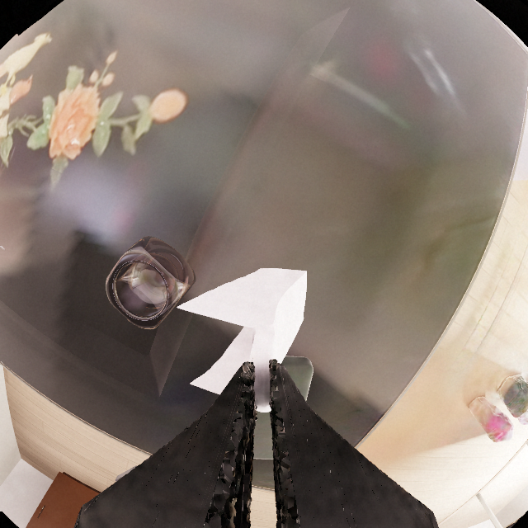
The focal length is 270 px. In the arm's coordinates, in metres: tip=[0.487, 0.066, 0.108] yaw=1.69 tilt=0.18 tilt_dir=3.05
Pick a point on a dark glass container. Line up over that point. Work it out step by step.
Dark glass container: pixel (152, 263)
Spot straight below the gripper: (258, 270)
Offset right in the image ≈ -0.081 m
Offset up in the image ≈ 0.022 m
Image right, in the arm's axes = (cos(yaw), sin(yaw)) = (cos(1.69), sin(1.69)) = (-0.119, 0.993)
Image up, in the arm's axes = (-sin(yaw), cos(yaw)) = (-0.993, -0.119)
Move = offset right × image right + offset up × image up = -0.081 × (-0.119, 0.993) + 0.022 × (-0.993, -0.119) = (-0.012, -0.083) m
New position = tip + move = (0.487, 0.066) + (-0.012, -0.083) = (0.475, -0.017) m
Distance to move = √((-0.012)² + (-0.083)²) = 0.084 m
Already lined up (within 0.02 m)? 0.084 ≥ 0.02, so no
